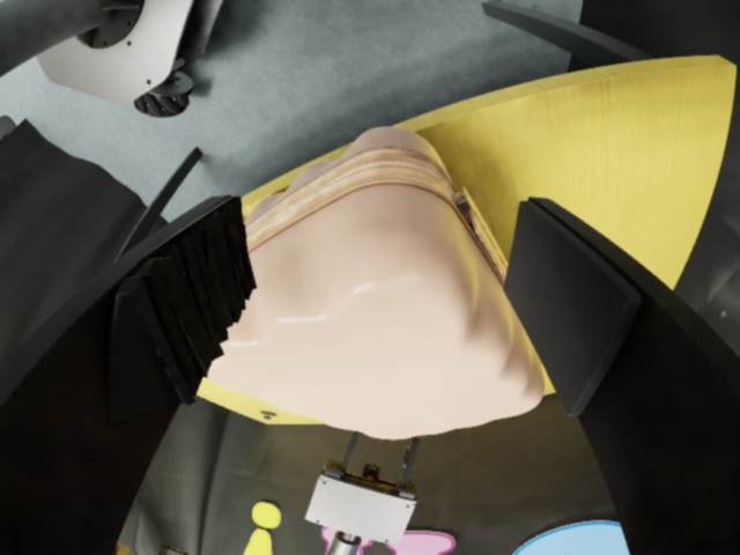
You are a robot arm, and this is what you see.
### Point <383, 0> or point <238, 91>, farther from camera?
Point <238, 91> is further.

### Say the depth of point <364, 291>.
Estimated at 12.7 cm.

### Which object has the greater depth, point <428, 476> or point <362, 75>?
Point <362, 75>, by depth.

### Give me the range from the camera to point <517, 197>.
About 25.1 cm.

